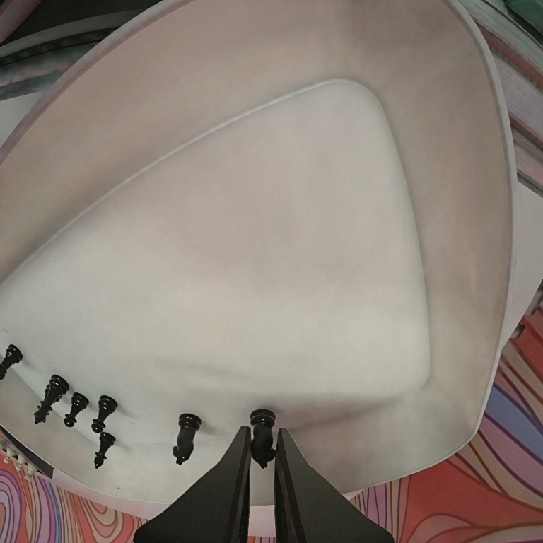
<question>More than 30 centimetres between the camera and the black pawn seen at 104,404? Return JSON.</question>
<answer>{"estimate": false}</answer>
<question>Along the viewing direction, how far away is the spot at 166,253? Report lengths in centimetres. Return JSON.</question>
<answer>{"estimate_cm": 8.7}</answer>
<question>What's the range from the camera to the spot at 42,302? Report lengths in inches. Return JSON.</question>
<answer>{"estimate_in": 3.8}</answer>
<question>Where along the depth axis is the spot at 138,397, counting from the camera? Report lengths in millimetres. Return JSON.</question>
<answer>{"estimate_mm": 126}</answer>
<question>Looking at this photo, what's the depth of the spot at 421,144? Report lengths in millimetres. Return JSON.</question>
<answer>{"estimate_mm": 61}</answer>
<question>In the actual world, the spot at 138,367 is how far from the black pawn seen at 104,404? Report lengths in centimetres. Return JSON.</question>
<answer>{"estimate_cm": 4.4}</answer>
